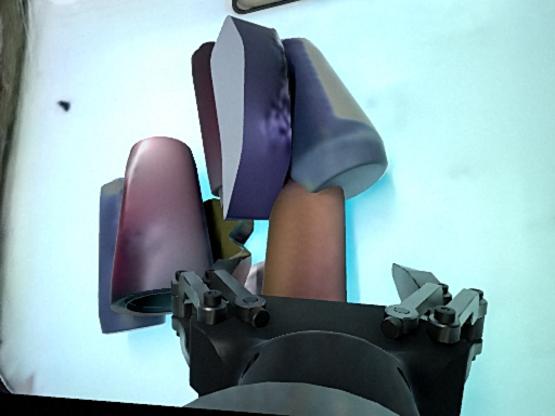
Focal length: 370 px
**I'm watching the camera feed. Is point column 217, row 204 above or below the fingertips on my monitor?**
Point column 217, row 204 appears above the fingertips in the shot.

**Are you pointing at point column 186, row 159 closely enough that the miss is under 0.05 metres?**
No.

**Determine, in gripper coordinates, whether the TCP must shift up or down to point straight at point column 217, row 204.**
It's up in the gripper's frame.

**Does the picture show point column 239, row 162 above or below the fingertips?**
Point column 239, row 162 appears above the fingertips in the picture.

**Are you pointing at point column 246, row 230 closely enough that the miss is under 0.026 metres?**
No.

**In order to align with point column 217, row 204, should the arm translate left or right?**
Confirmed: left.

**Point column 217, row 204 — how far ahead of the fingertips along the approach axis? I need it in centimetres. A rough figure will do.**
Around 2 centimetres to go.

